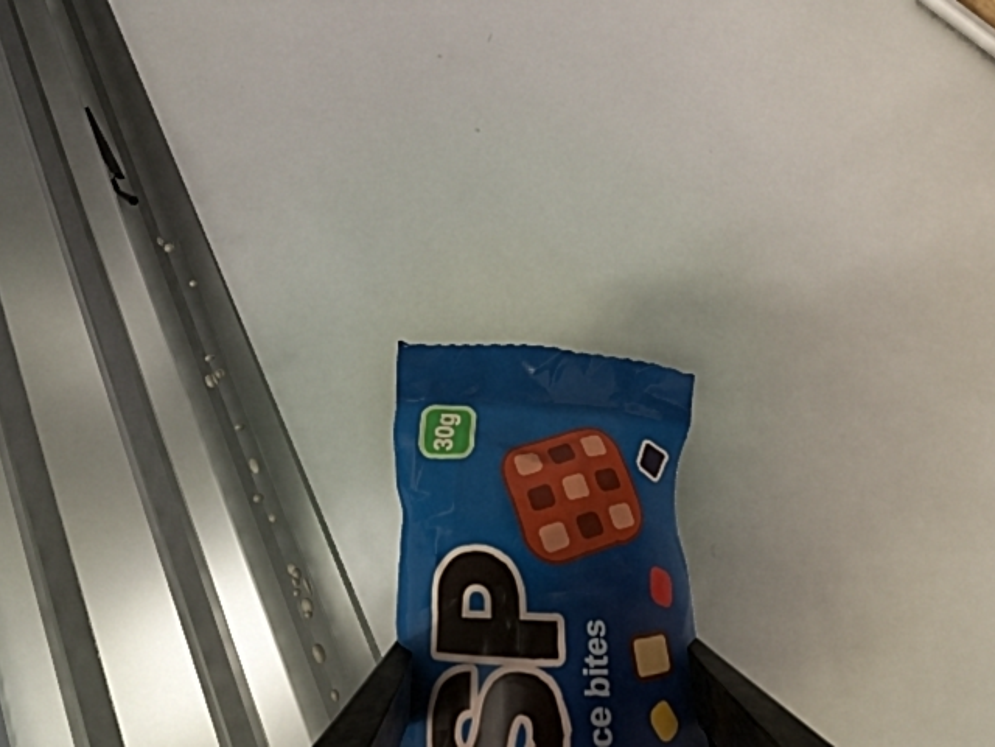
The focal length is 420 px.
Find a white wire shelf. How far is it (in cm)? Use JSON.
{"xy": [978, 31], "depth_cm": 17.2}
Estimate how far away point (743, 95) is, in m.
0.17
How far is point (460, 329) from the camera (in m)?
0.14
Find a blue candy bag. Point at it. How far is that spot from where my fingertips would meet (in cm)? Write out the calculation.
Where the fingertips would meet: at (543, 650), depth ≈ 8.2 cm
Blue candy bag: at (583, 509), depth ≈ 7.5 cm
Forward = object depth − fingertip depth = 7.5 − 8.2 = -0.7 cm
Right of the fingertips ≈ 0.7 cm
Down from the fingertips ≈ -3.0 cm
Straight-line distance = √(forward² + right² + down²) = √((-0.7)² + 0.7² + (-3.0)²) = 3.2 cm
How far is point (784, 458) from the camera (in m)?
0.13
